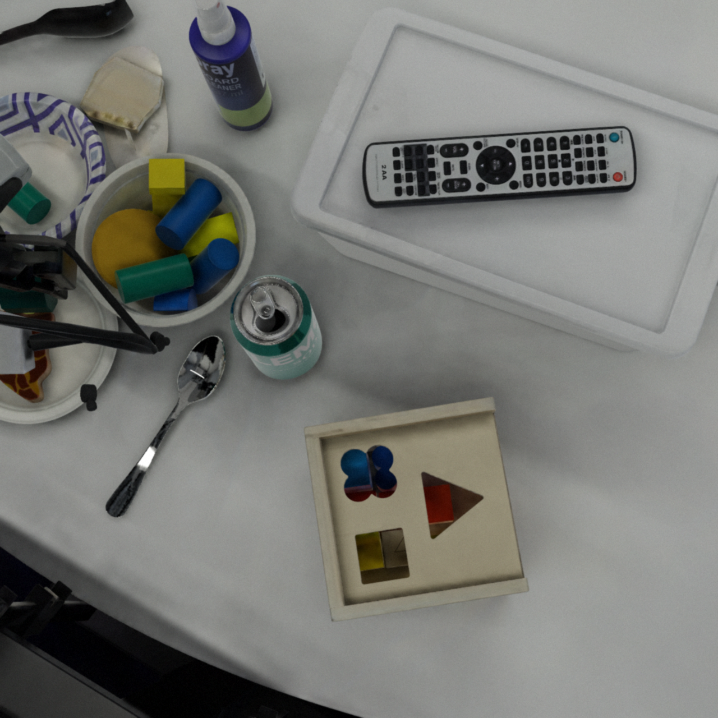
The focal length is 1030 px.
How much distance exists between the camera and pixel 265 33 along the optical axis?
3.192 ft

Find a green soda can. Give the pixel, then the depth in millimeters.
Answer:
[263, 305], 795 millimeters

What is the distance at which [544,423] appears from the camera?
88.3cm

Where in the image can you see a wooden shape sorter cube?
(495, 567)

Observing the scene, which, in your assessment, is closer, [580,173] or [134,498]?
[580,173]

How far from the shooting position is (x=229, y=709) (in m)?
1.258

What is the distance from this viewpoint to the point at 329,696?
2.777 ft

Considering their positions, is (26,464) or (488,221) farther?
(26,464)

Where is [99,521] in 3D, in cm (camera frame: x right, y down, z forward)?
(-22.4, 14.0, 88.6)

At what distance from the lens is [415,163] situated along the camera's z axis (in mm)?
784

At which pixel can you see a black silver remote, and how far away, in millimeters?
(523, 156), 780 millimeters

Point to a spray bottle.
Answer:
(222, 72)

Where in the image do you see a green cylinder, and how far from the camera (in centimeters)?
(129,288), 85.3 centimeters

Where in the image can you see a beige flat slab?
[109,96]

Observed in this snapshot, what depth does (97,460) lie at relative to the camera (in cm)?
89.8

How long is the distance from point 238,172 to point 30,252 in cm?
22.6

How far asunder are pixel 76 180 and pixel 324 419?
0.321m

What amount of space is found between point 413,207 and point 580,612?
0.359 metres

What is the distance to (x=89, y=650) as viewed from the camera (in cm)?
159.9

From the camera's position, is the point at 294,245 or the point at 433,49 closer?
the point at 433,49

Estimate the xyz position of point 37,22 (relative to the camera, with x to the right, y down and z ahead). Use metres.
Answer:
(-0.297, -0.312, 0.953)

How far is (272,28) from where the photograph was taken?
0.974 meters

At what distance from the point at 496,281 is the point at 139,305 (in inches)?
12.83
